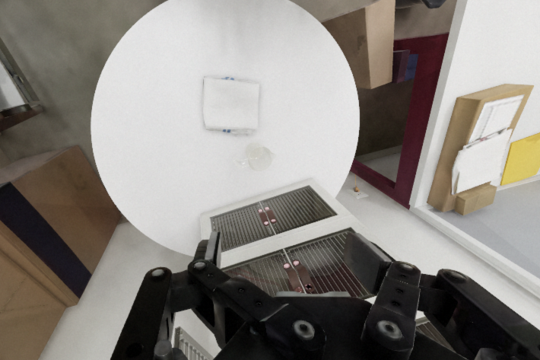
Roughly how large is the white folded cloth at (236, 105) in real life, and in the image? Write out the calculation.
Physical span ≈ 16.8 cm
Endpoints: (202, 104), (257, 107)
Span in the image = √((257 − 202)² + (107 − 104)²) = 55 px
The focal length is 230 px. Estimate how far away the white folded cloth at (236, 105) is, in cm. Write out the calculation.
Distance from the camera = focal length × physical span ÷ span in the image = 230 × 16.8 ÷ 55 = 70.3 cm
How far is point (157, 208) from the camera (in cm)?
84.5
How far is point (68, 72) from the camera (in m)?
1.171
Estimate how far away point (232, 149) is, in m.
0.772
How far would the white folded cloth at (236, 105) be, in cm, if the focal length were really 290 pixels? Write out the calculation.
Distance from the camera = focal length × physical span ÷ span in the image = 290 × 16.8 ÷ 55 = 88.6 cm
